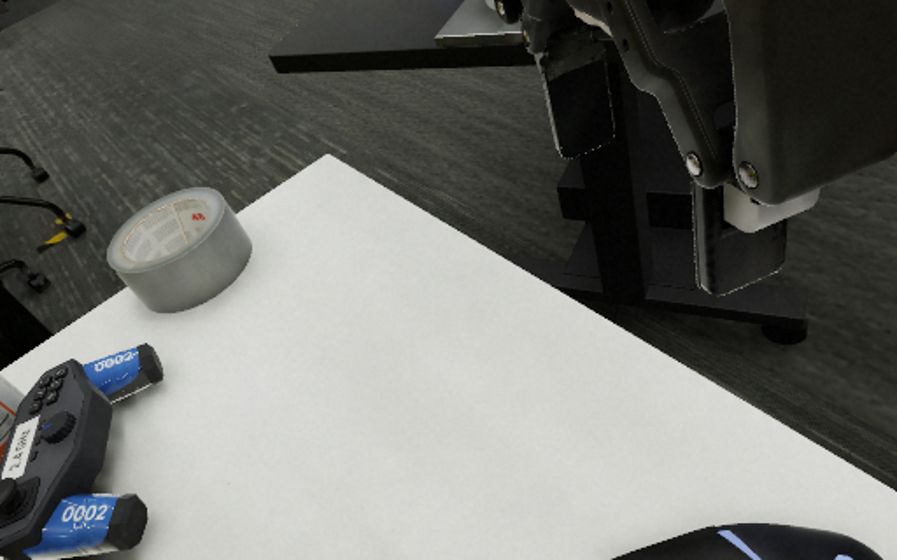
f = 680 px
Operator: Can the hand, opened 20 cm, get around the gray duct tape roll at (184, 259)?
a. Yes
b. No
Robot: a.
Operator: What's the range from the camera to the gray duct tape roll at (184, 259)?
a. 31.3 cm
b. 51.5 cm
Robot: b.
